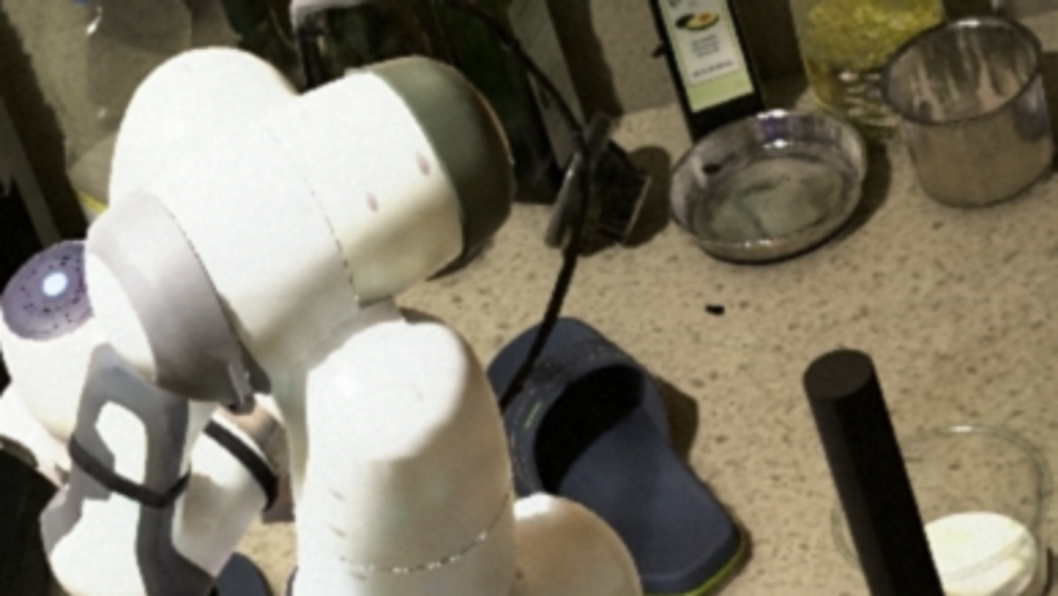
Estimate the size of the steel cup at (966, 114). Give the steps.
True size ≈ 12.3 cm
Endpoints: (955, 19), (977, 207)
Size in pixels = √((977 − 955)² + (207 − 19)²) = 189 px
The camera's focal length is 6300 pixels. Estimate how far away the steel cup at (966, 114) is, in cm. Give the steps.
Distance from the camera = focal length × true size ÷ size in pixels = 6300 × 12.3 ÷ 189 = 410.0 cm
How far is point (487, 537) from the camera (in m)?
3.14
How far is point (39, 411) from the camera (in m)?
3.49
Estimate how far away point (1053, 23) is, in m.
4.13
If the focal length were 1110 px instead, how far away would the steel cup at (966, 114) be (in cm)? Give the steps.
Distance from the camera = focal length × true size ÷ size in pixels = 1110 × 12.3 ÷ 189 = 72.2 cm
